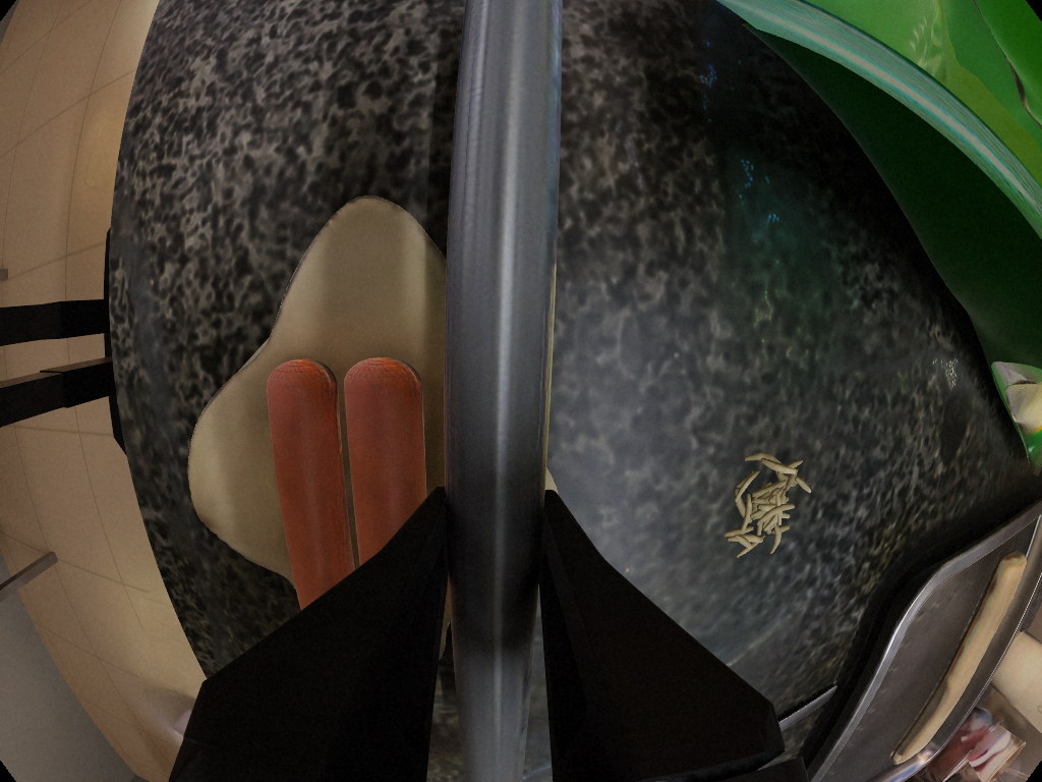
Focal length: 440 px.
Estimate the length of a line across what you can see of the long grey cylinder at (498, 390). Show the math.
Real size ≈ 2.2 cm
Edge pixels: (443, 388), (550, 392)
Size in pixels = √((550 − 443)² + (392 − 388)²) = 107 px
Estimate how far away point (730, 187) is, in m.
0.136
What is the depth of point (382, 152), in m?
0.130
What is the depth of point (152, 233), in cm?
12.9
